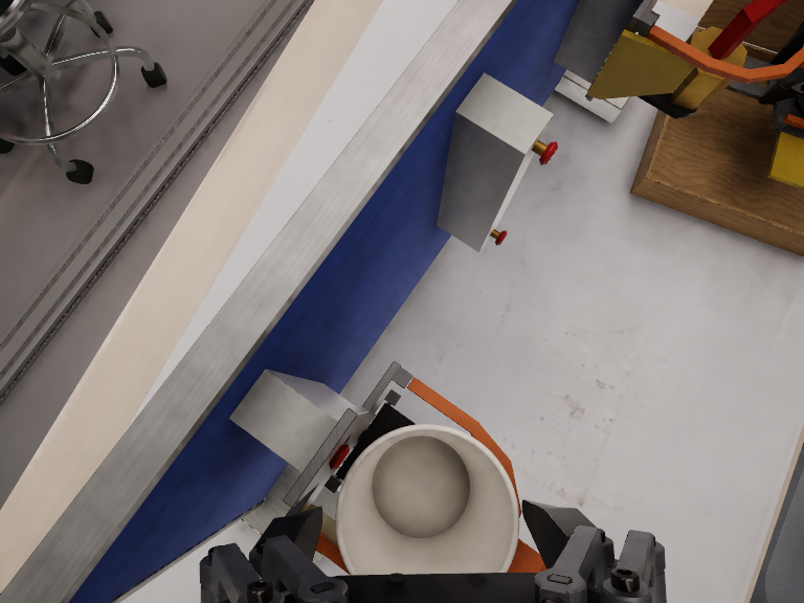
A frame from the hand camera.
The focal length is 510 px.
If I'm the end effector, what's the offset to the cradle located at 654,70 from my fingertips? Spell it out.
Right thirteen centimetres, then up twenty-two centimetres, then forward five centimetres

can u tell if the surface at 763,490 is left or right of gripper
Right

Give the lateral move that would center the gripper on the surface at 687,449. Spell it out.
Right twenty-three centimetres

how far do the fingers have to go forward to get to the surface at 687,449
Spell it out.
Twenty-one centimetres

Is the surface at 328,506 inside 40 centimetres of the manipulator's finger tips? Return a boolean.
True

